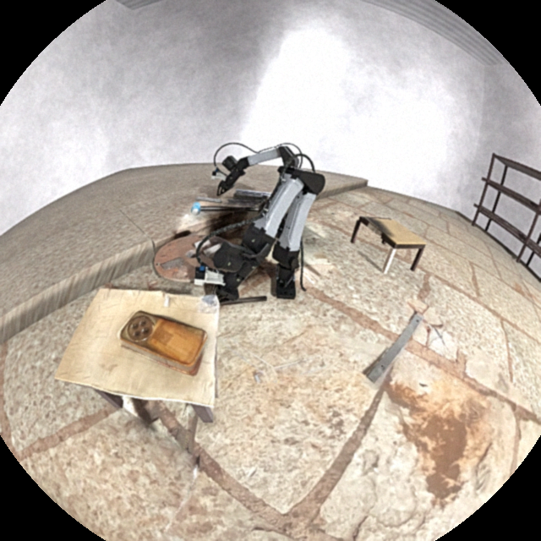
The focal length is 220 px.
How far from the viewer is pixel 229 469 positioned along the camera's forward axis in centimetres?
30.6

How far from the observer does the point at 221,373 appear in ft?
1.651

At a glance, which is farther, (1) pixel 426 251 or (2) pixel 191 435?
(1) pixel 426 251

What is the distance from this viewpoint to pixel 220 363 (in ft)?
1.731

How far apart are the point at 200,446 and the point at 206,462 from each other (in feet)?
0.129

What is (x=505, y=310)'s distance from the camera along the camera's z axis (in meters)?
0.735

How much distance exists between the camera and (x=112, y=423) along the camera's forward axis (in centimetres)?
32.8

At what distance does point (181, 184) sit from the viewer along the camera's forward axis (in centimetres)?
164.2

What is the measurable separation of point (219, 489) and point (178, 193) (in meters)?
1.624

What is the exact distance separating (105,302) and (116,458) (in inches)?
14.63

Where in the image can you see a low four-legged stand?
(139, 374)

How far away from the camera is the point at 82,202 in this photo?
134.0cm

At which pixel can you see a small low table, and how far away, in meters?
(405, 240), 0.878 meters

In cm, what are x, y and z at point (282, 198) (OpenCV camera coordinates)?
(3.3, -19.7, 57.1)

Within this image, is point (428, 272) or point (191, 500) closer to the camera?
point (191, 500)

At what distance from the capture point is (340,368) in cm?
53.6

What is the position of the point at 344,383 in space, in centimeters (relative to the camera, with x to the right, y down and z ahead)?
(19.3, 29.5, 49.6)

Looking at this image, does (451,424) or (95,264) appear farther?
(95,264)

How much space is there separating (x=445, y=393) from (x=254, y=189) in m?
1.618
